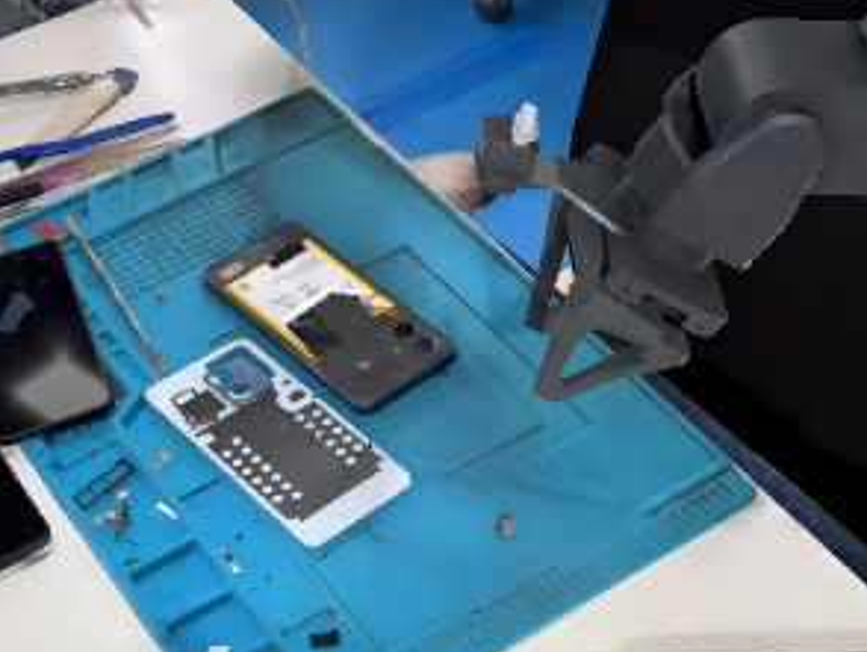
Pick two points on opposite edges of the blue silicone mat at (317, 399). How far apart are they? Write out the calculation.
True size ≈ 30.9 cm
Edge pixels: (83, 538), (527, 276)
Size in pixels = sqrt((527 - 83)^2 + (538 - 276)^2) = 516 px
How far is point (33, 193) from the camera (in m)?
1.076
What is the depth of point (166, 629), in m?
0.818
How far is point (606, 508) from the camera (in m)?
0.855
